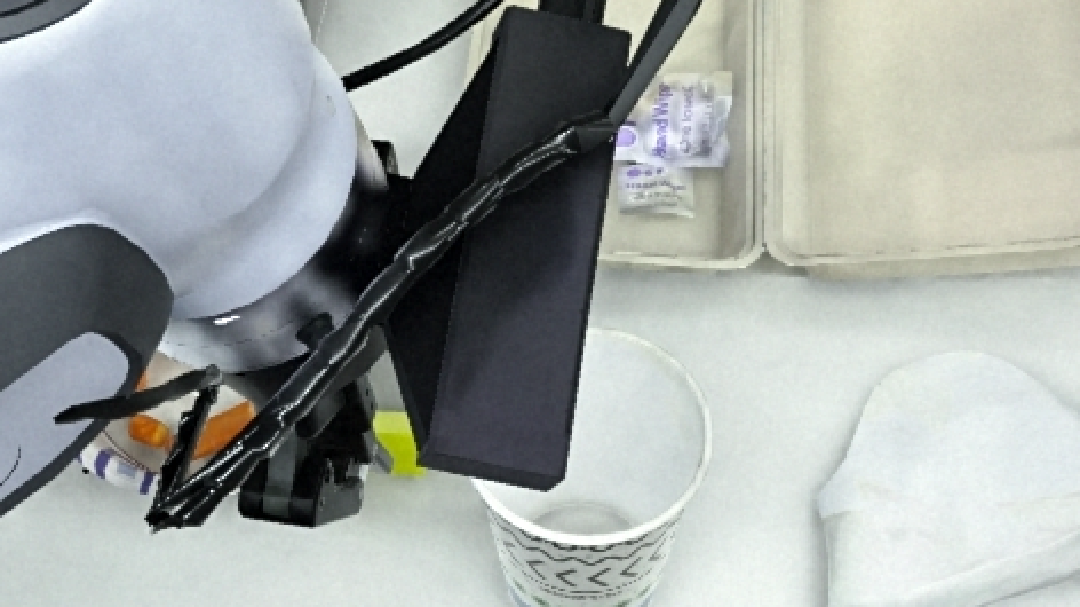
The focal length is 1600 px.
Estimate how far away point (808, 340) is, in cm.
71.2
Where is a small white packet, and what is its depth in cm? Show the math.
Position in the image: (660, 193)
Endpoints: (618, 188), (693, 190)
Size in the image = sqrt((693 - 618)^2 + (190 - 188)^2) = 75 px
Real size: about 3.5 cm
Distance = focal length * real size / size in the image = 1600 * 3.5 / 75 = 74.7 cm
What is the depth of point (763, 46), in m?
0.768
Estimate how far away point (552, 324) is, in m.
0.440
